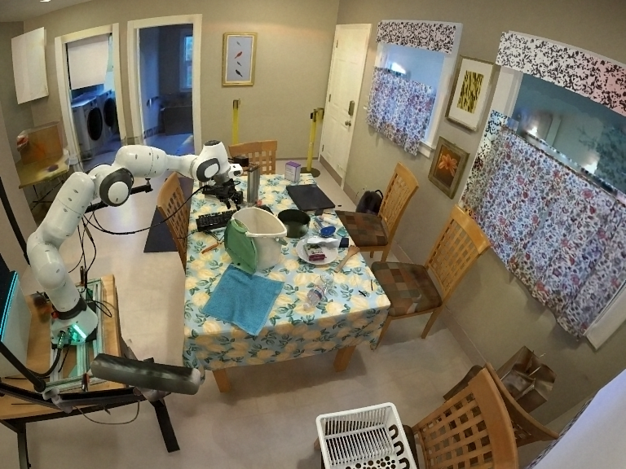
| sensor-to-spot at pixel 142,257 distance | 2.35 m. |
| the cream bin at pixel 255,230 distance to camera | 1.51 m. |
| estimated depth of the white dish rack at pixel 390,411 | 1.06 m. |
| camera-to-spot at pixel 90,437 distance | 1.07 m. |
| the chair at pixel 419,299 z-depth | 1.74 m. |
